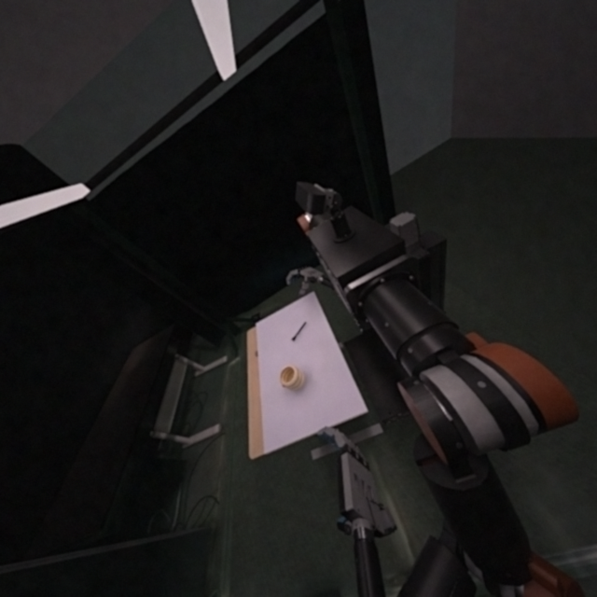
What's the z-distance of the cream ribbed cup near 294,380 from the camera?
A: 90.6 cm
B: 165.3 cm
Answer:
A: 90.6 cm
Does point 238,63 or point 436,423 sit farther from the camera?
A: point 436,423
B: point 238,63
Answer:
B: point 238,63
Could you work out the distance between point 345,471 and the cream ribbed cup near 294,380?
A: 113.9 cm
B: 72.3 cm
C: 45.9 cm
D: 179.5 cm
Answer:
C: 45.9 cm
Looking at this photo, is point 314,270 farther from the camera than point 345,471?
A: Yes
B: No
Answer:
A: Yes
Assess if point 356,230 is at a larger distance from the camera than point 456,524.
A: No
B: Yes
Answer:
B: Yes
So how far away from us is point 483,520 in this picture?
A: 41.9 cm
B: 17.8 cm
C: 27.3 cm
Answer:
C: 27.3 cm
